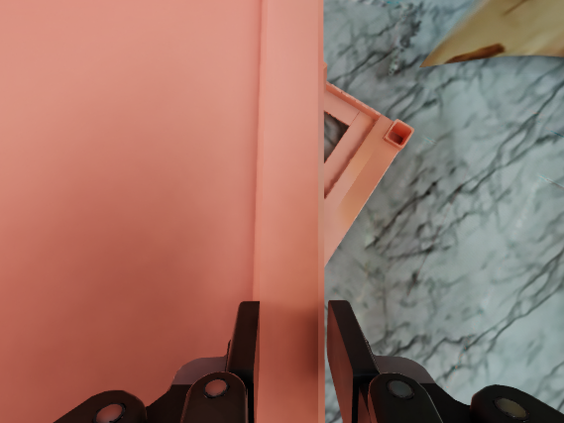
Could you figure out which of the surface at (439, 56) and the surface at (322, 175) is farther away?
That's the surface at (439, 56).

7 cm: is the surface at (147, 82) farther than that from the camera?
Yes.

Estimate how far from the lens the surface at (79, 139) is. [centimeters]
It's about 12.0 cm away.

